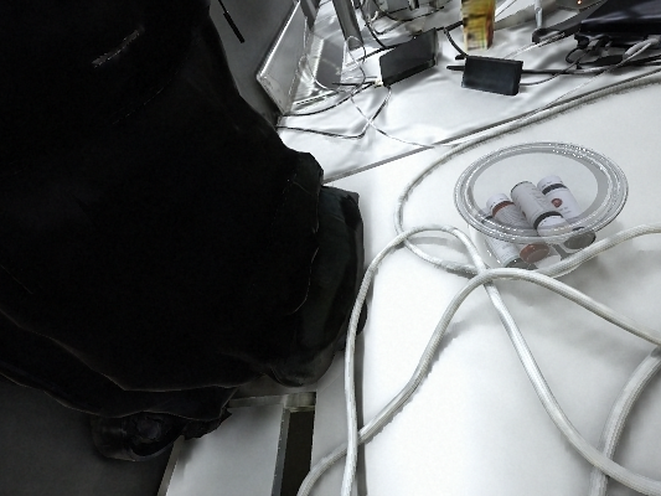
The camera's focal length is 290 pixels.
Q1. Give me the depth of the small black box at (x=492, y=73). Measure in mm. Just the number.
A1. 448

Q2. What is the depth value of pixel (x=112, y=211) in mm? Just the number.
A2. 194

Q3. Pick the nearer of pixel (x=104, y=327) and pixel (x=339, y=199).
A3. pixel (x=104, y=327)

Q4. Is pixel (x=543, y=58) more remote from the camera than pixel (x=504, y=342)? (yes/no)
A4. Yes.

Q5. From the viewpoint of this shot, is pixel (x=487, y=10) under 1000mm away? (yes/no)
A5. Yes.

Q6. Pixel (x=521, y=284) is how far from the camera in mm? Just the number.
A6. 266

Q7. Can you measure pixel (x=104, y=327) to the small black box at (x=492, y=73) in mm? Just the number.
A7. 584

